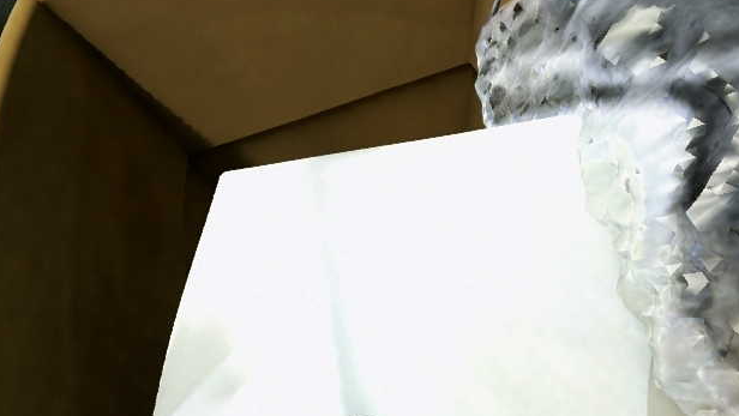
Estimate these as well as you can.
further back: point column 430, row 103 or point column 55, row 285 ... Point column 430, row 103
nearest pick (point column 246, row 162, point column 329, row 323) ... Point column 329, row 323
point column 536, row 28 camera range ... 0.154 metres
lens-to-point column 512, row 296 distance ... 0.118 metres
